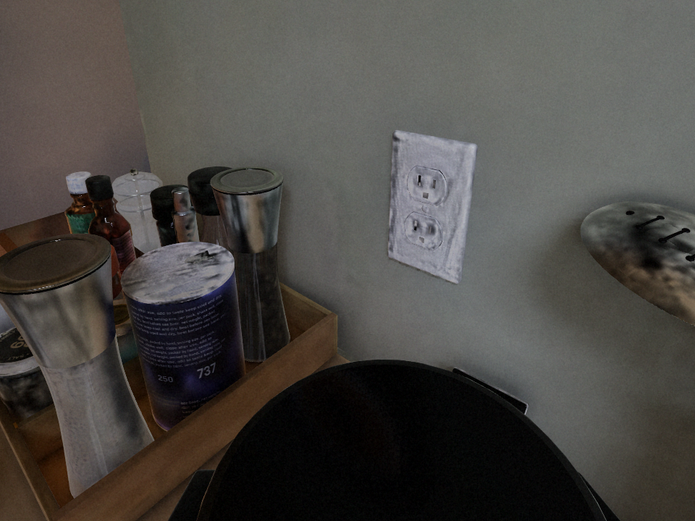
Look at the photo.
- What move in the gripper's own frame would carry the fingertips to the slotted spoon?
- 13.3 centimetres right, then 2.3 centimetres up, then 12.3 centimetres forward
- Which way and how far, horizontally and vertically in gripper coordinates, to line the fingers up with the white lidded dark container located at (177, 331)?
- 13.1 centimetres left, then 4.5 centimetres down
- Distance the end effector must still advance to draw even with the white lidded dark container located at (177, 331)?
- around 24.7 centimetres
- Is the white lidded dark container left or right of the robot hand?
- left
